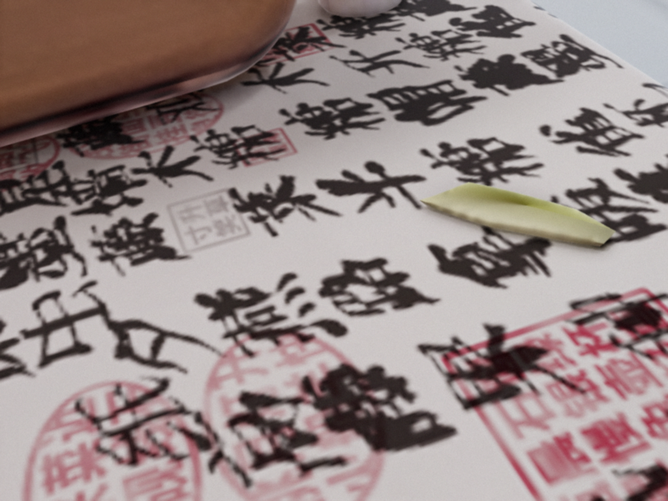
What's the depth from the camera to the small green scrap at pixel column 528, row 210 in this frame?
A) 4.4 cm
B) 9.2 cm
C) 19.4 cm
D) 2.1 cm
C
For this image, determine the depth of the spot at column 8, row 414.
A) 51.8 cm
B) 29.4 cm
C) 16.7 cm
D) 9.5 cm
C
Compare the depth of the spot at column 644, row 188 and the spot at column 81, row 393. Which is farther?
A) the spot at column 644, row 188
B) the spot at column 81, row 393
A
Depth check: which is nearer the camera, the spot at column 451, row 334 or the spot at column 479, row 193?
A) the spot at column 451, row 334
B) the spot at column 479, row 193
A
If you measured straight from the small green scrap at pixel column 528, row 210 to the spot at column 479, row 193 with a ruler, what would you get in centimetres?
1.3 cm
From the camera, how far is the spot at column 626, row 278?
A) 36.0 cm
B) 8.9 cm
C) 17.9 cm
C
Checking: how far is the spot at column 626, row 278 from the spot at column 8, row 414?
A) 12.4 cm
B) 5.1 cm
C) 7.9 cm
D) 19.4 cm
A
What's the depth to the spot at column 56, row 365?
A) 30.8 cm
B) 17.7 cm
B
